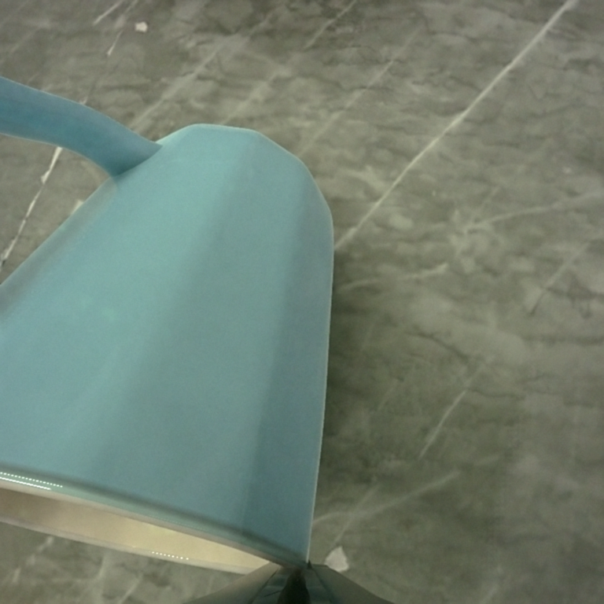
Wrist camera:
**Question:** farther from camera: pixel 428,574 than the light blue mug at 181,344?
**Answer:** Yes

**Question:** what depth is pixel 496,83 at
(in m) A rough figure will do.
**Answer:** 0.18 m

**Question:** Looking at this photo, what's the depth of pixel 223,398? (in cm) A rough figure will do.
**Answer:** 6 cm

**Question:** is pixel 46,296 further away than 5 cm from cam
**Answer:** Yes

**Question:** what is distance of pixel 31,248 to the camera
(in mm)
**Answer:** 172 mm

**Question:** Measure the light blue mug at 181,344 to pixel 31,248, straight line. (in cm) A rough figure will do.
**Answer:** 15 cm

